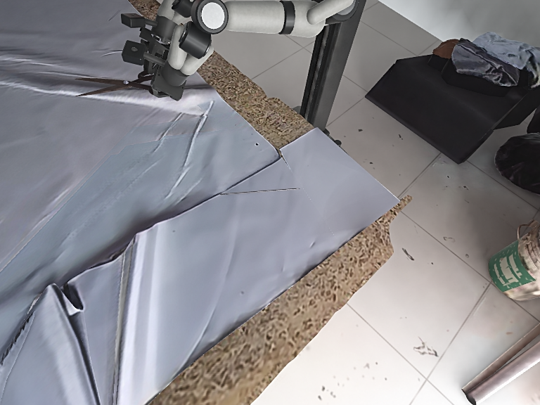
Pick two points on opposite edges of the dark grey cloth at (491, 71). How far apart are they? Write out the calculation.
Physical span ≈ 37.1 cm
Endpoints: (453, 50), (514, 85)
Apparent span = √((514 − 453)² + (85 − 50)²) = 70 px
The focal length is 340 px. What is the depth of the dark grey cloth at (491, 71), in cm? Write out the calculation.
Depth = focal length × physical span / apparent span = 340 × 37.1 / 70 = 180.2 cm
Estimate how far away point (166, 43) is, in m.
0.863
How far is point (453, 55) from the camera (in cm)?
182.6
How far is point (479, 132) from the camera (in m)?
1.874
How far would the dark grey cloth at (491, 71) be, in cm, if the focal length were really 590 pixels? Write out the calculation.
Depth = focal length × physical span / apparent span = 590 × 37.1 / 70 = 312.7 cm
